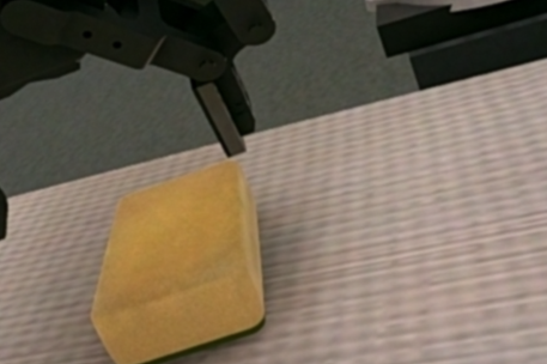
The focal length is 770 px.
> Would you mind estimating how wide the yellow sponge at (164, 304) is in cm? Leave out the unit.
7.6
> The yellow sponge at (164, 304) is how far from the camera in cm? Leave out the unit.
30.8
